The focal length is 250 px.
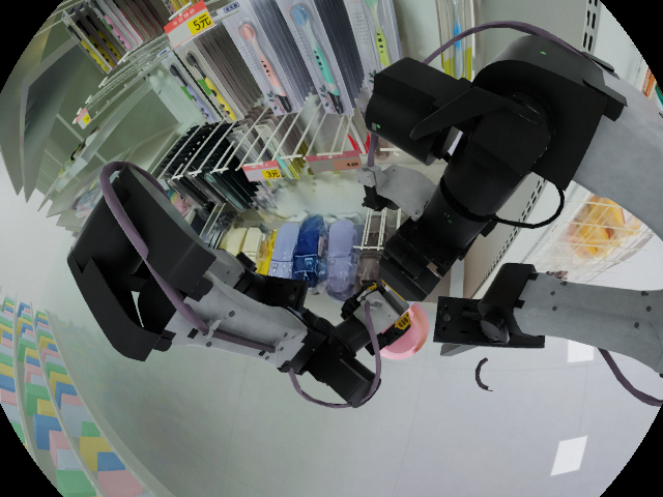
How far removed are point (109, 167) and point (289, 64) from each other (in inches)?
13.93

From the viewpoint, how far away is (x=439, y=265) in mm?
209

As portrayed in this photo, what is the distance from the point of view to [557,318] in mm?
169

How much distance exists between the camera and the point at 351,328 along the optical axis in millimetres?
383

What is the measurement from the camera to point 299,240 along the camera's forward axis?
102.9 cm

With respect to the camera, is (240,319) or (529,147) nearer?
(529,147)

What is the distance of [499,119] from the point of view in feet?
0.267

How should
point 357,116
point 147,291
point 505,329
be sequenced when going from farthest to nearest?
point 357,116 > point 505,329 > point 147,291

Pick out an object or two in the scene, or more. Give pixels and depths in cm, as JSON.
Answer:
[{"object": "lavender toothbrush packet", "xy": [205, 106], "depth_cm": 45.3}, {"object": "coral pink toothbrush packet", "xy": [256, 46], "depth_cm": 27.4}, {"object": "lavender slippers", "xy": [345, 272], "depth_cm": 90.3}, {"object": "black toothbrush packet", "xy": [227, 188], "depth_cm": 60.2}, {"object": "red price label", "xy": [180, 29], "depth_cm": 17.2}]

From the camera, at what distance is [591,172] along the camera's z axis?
0.069 m

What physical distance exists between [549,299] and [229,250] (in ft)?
3.870

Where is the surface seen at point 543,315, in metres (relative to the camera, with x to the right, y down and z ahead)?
(0.215, 0.068, 0.186)

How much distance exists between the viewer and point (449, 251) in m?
0.218

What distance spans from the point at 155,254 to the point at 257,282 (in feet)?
1.150

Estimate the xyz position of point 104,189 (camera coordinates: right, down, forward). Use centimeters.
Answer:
(-14.3, -3.7, 11.0)

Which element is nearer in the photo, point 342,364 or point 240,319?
point 240,319

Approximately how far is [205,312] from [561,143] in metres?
0.224

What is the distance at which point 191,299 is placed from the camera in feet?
0.458
